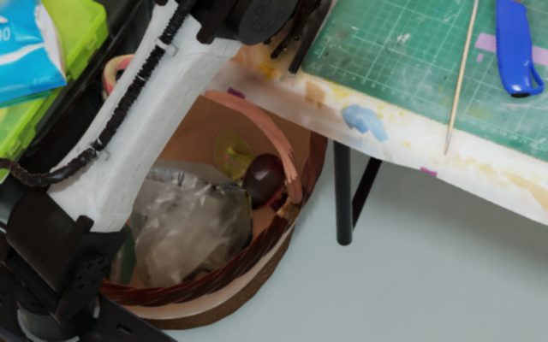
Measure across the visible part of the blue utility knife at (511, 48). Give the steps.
Actual size ≈ 3.5 cm
Opposite edges: (496, 52), (532, 43)
Apparent size = √((532 − 496)² + (52 − 43)²) = 37 px
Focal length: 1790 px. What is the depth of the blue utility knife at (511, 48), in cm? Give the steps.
Distance = focal length × actual size / apparent size = 1790 × 3.5 / 37 = 169.3 cm
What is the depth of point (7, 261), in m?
1.500
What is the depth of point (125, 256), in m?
2.385
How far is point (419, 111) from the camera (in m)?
1.673
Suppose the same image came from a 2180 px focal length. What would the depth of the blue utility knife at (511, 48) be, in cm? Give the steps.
Distance = focal length × actual size / apparent size = 2180 × 3.5 / 37 = 206.2 cm
